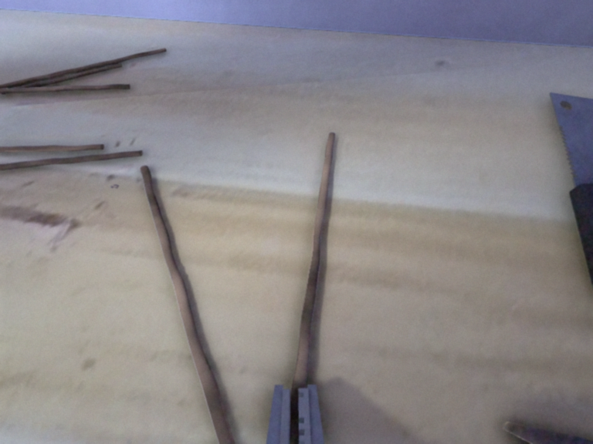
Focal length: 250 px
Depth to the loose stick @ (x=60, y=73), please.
approximately 259 mm

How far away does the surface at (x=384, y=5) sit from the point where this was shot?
approximately 307 mm

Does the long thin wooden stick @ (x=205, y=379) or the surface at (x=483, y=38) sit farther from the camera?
the surface at (x=483, y=38)

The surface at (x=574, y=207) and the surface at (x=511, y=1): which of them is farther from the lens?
the surface at (x=511, y=1)

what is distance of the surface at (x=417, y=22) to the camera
approximately 316 mm

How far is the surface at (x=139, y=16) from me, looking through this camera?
approximately 353 mm

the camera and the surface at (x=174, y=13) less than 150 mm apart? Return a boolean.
false

